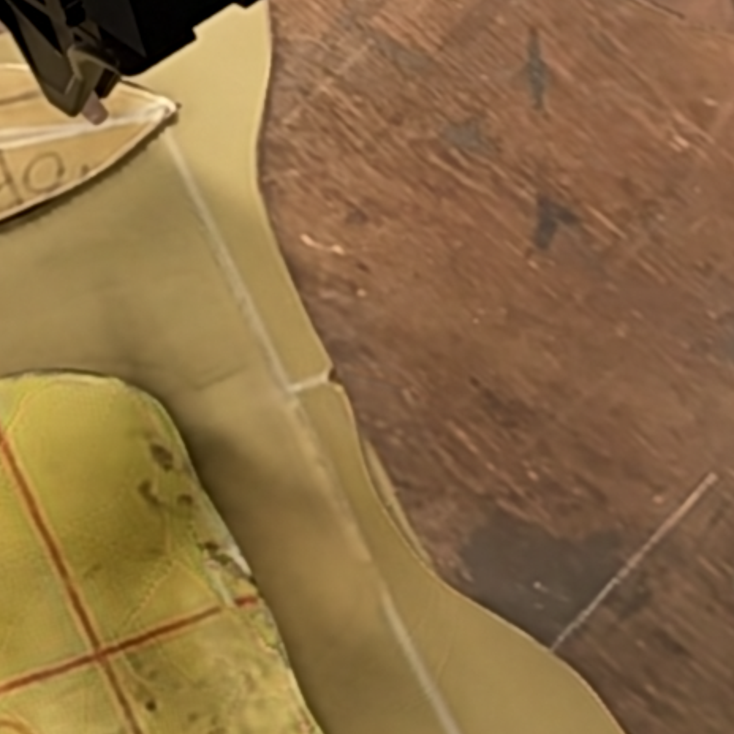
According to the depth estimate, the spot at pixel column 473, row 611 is 1.49 m from the camera.
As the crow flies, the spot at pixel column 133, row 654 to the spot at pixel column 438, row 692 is 0.08 m.
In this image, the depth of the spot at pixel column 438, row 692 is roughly 1.47 m.
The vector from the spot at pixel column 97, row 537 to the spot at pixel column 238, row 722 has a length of 0.07 m.
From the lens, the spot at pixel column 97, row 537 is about 1.50 m away.
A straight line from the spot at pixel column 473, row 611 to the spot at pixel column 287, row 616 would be 0.05 m long.
